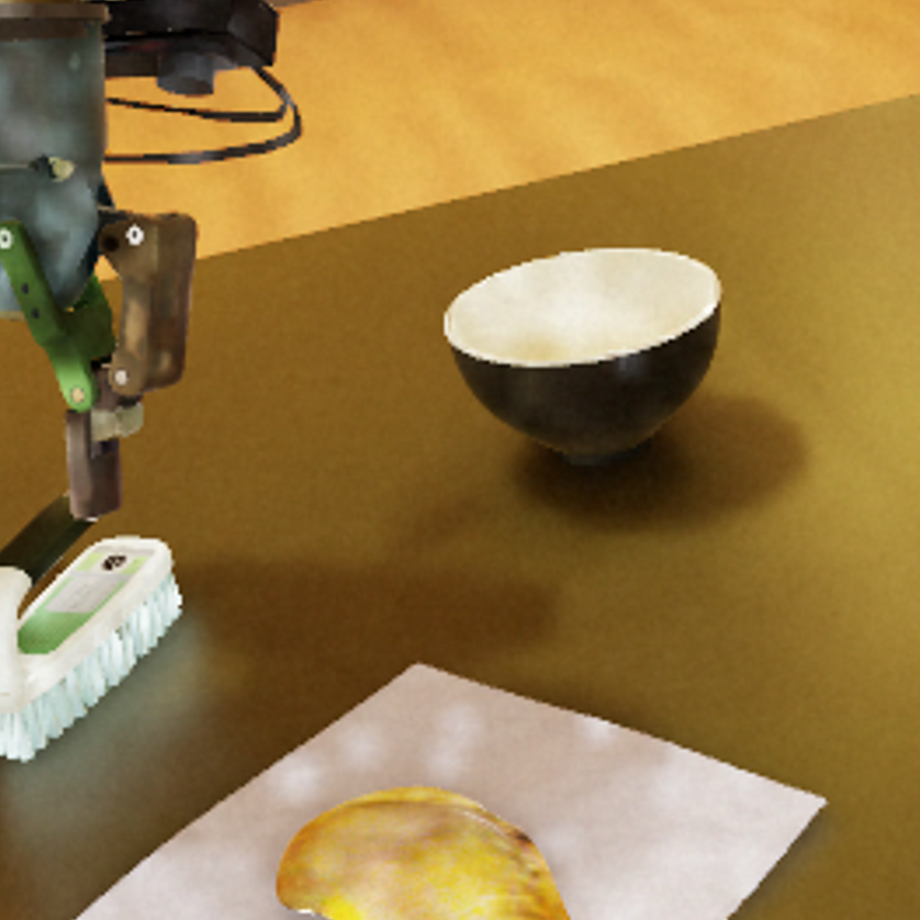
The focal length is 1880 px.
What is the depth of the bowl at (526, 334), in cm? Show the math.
Physical size ~ 10.3 cm
Opposite edges: (454, 356), (712, 356)
Size in the image = 712 - 454 = 258 px
Depth = focal length * physical size / size in the image = 1880 * 10.3 / 258 = 75.1 cm
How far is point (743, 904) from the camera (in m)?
0.526
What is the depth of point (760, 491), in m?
0.737
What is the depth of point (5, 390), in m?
0.976
